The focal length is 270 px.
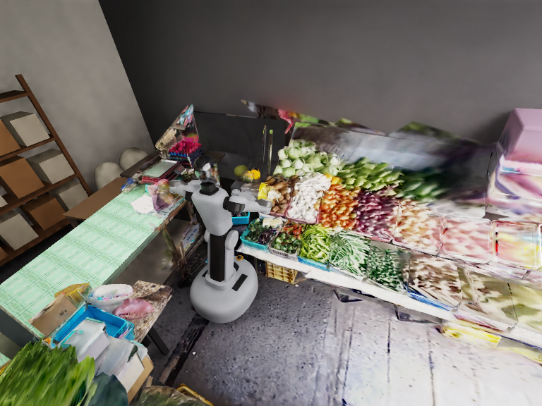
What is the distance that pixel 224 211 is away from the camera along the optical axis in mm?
1955

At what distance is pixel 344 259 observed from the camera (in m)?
2.13

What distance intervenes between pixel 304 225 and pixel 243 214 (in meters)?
0.65

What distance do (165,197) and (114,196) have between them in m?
0.82

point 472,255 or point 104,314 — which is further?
point 472,255

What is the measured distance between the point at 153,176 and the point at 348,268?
6.540 feet

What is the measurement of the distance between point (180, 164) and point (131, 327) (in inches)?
65.08

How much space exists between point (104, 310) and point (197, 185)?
1167mm

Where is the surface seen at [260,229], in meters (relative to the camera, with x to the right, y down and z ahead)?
(-0.101, 0.260, 2.608)

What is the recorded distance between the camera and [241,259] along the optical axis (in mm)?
2552

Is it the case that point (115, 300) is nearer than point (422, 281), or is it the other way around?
point (115, 300)

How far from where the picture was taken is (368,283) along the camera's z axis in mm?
2117

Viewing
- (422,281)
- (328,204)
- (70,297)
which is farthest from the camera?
(328,204)

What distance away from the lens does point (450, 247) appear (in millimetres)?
2099

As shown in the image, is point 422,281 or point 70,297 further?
point 422,281

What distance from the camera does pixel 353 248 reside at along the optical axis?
2.14m

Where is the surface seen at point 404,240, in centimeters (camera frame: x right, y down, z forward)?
(111.0, 30.7, 220.0)

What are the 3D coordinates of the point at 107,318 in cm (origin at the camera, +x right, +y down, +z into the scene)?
(-105.3, 74.8, 170.9)

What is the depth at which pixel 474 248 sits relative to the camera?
205.9cm

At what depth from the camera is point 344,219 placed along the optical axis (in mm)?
2357

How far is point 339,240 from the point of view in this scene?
7.288 feet

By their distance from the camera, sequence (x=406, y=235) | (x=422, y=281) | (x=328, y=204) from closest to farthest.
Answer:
1. (x=422, y=281)
2. (x=406, y=235)
3. (x=328, y=204)

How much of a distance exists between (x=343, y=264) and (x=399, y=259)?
0.47m
